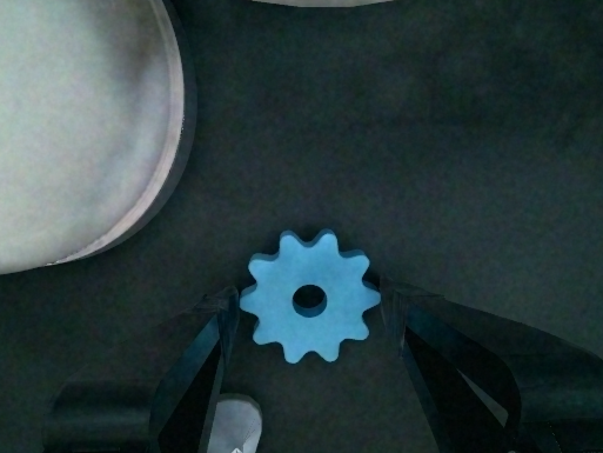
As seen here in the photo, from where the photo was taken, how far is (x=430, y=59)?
13.7cm

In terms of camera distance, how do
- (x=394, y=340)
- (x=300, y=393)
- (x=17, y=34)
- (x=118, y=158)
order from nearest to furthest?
(x=17, y=34) < (x=118, y=158) < (x=394, y=340) < (x=300, y=393)

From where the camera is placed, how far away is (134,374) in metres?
0.074

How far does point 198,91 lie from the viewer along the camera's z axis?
135mm

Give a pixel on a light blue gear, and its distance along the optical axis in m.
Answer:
(294, 260), 0.140 m

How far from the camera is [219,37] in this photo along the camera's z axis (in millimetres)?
132

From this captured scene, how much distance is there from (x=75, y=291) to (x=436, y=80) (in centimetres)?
16.0

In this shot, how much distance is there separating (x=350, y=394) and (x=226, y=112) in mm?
127

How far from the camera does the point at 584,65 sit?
14.0 centimetres

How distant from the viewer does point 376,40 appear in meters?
0.135

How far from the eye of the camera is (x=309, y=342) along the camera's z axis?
0.482ft

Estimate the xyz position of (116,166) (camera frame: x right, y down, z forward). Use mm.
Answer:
(-50, -16, 101)

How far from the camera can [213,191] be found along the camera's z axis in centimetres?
14.3

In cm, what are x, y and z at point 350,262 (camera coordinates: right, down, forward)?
(1.8, 1.4, 14.1)

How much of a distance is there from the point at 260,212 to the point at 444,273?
3.08 inches

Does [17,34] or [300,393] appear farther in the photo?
[300,393]

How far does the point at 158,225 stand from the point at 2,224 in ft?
0.191

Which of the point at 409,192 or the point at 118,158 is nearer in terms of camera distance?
the point at 118,158
